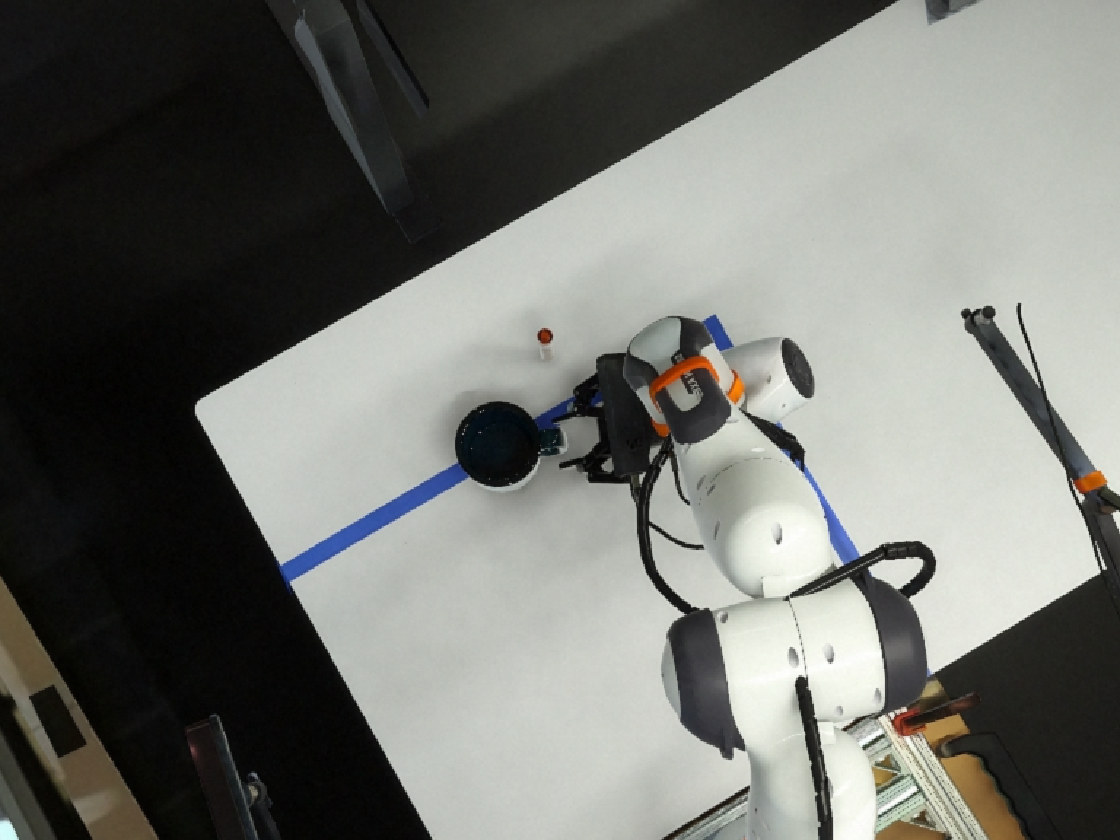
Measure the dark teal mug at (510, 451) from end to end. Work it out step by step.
Real size ≈ 10.7 cm
Opposite edges: (459, 425), (538, 466)
Size in pixels = √((538 − 459)² + (466 − 425)²) = 89 px
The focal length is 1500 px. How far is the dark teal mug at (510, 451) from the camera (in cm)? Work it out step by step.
Distance = focal length × real size ÷ size in pixels = 1500 × 10.7 ÷ 89 = 180.3 cm
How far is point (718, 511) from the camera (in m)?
1.281
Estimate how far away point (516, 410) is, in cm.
180.3
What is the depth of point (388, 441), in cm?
189.5
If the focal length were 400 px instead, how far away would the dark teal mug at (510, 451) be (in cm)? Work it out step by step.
Distance = focal length × real size ÷ size in pixels = 400 × 10.7 ÷ 89 = 48.1 cm
